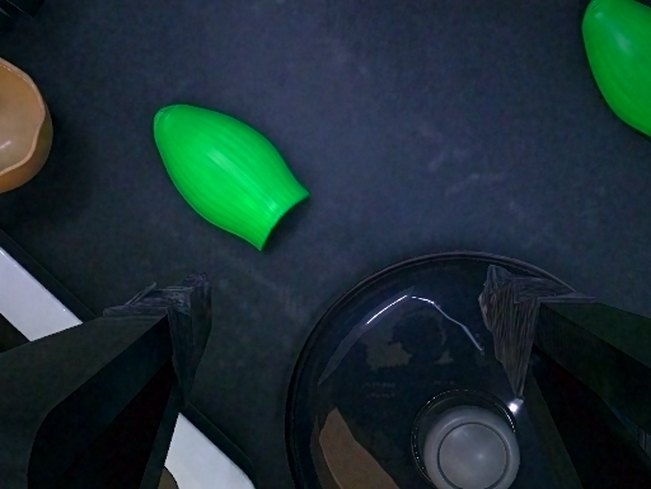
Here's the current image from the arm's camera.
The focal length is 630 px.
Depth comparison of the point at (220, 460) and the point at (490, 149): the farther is the point at (490, 149).
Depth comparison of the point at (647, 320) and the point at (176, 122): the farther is the point at (176, 122).
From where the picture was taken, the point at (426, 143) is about 213 millimetres away.
